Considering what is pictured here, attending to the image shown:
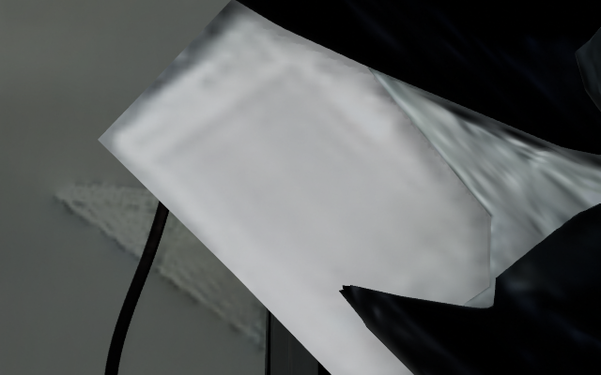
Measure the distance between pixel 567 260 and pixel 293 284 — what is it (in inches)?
2.57

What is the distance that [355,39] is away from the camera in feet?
0.81

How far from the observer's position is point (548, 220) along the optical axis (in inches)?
9.60

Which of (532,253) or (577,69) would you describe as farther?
(577,69)

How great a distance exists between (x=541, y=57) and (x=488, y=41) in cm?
1.3

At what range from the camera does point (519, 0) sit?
0.24m

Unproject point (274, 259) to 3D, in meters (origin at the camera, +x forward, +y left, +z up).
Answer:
(0.243, 0.006, -0.017)

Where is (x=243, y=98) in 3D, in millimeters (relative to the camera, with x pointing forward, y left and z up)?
(254, 14, 22)

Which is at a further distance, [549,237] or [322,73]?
[322,73]

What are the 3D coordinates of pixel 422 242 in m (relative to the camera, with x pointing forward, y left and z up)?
(0.246, -0.030, -0.013)

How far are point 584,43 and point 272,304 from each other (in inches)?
3.83

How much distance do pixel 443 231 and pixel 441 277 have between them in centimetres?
1.2

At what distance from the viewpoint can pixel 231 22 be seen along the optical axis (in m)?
0.26

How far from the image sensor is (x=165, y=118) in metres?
0.25

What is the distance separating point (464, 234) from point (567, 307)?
42 millimetres

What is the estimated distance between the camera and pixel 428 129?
25.0 centimetres

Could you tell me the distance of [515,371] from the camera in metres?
0.21

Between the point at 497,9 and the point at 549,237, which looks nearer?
the point at 549,237

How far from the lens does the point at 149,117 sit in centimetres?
25.2

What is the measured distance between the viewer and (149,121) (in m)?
0.25

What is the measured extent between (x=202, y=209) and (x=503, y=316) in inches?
3.07
